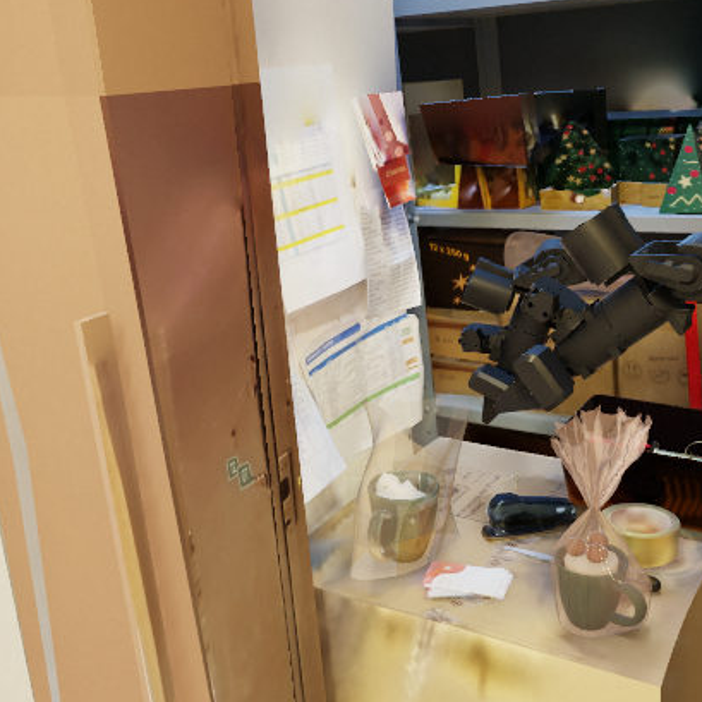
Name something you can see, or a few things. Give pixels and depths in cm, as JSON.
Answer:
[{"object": "clear cellophane wrapped gift", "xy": [596, 548], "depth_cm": 107.4}, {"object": "brown door", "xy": [131, 222], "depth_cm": 83.7}, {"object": "clear cellophane bag", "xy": [409, 478], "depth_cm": 111.8}, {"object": "black stapler", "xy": [505, 510], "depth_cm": 132.7}]

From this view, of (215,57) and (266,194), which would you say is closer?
(215,57)

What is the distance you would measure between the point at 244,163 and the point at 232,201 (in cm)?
4.1

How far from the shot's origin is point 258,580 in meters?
1.02

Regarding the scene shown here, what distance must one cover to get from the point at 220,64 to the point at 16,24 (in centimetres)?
17.5

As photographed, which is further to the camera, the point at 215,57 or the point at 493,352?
the point at 493,352

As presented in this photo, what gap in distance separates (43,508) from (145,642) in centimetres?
16.4

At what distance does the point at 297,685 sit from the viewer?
110.5cm

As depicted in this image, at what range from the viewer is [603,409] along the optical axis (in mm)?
1549

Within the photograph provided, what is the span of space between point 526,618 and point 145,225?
0.65 m

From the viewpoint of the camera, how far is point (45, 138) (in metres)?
0.84

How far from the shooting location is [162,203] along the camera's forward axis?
2.831 feet

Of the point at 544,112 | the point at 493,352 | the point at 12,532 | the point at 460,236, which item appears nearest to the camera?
the point at 12,532

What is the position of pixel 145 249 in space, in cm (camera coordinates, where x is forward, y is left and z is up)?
(85.2, 17.5, 8.6)

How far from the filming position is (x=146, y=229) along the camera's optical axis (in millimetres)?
852

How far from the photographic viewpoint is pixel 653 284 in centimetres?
97.3

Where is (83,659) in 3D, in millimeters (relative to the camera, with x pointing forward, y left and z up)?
(1007, 275, -318)

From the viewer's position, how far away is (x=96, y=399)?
2.802 ft
